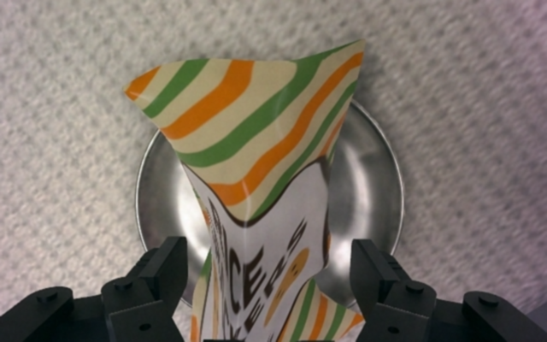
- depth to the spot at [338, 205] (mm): 198
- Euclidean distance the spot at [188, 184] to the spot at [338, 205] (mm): 83
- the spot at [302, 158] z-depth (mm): 142
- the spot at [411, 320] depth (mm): 82
